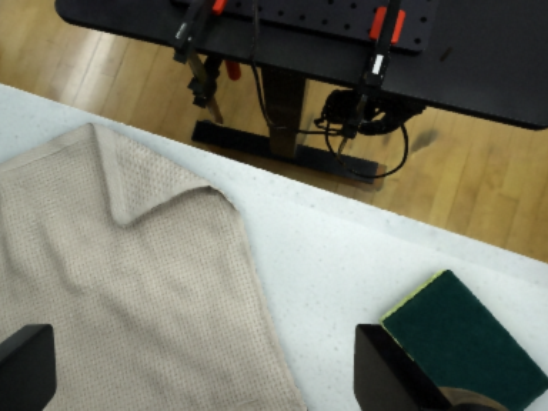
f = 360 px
Looking at the wrist camera feed, what's the up/down separation between the point at 170,42 and the gripper's pointing line?
(a) up 18.8 centimetres
(b) down 18.8 centimetres
(a) up 18.8 centimetres

How far above or below the gripper's pointing line does the point at 154,189 sit in the in-hand camera?
(a) up 3.5 centimetres
(b) down 3.5 centimetres
(a) up 3.5 centimetres

Along the approach axis only, how far from the fingertips to the point at 159,39?
(a) 34.7 centimetres
(b) 48.6 centimetres
(a) 34.7 centimetres

Is the point at 159,39 left or right of the gripper, and by how much?
(a) left 8.8 centimetres
(b) right 8.8 centimetres
(a) left 8.8 centimetres

How far left or right should I steer the arm to line up with the point at 154,189?
(a) left 6.5 centimetres
(b) right 6.5 centimetres
(a) left 6.5 centimetres

